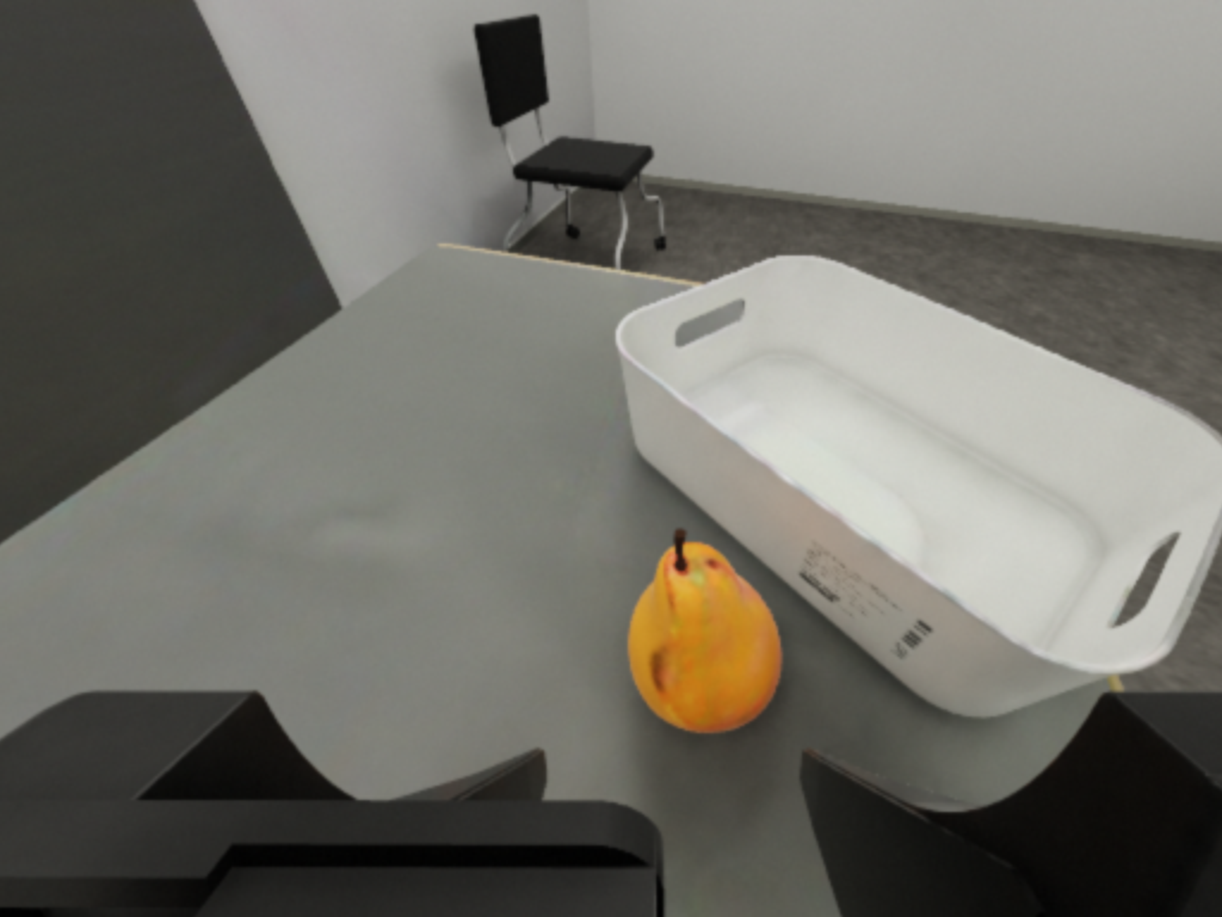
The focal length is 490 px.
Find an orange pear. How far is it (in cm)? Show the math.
Pixel: (681, 660)
Edges: (667, 720), (742, 579)
Size in the image = √((742 - 667)² + (720 - 579)²) = 160 px
True size ≈ 6.6 cm
Distance = focal length · true size / size in the image = 490 · 6.6 / 160 = 20.2 cm
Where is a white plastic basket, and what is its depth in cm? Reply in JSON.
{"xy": [1022, 540], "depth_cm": 30.9}
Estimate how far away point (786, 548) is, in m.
0.255
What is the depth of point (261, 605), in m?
0.263
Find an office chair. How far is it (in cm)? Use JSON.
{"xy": [583, 165], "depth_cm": 176.3}
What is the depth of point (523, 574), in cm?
28.1
